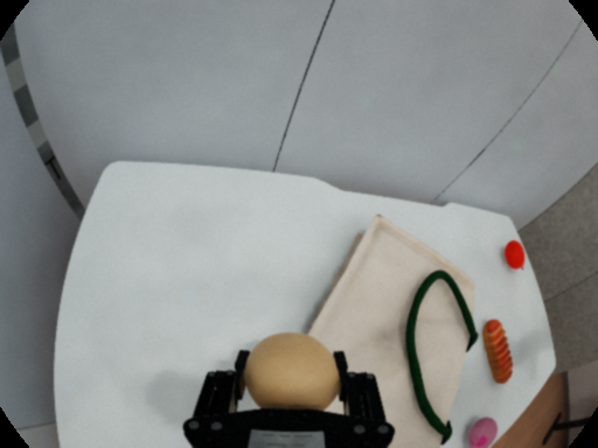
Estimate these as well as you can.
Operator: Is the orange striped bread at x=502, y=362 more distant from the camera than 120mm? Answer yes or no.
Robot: yes
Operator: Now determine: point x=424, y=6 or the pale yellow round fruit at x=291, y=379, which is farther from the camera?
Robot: point x=424, y=6
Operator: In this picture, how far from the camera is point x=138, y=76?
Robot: approx. 22.6cm
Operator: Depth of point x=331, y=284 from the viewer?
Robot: approx. 33.0cm
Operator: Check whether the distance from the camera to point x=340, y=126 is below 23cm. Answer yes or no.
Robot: no
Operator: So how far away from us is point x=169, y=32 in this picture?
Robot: approx. 18.9cm
